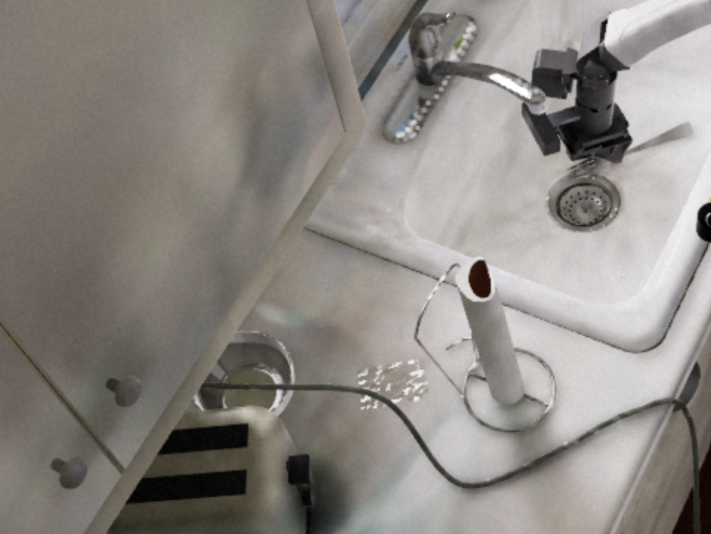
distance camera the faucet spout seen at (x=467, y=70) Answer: 1.78 meters
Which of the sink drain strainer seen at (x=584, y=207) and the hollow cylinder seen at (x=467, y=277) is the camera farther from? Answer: the sink drain strainer
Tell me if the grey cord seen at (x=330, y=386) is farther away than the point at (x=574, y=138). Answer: no
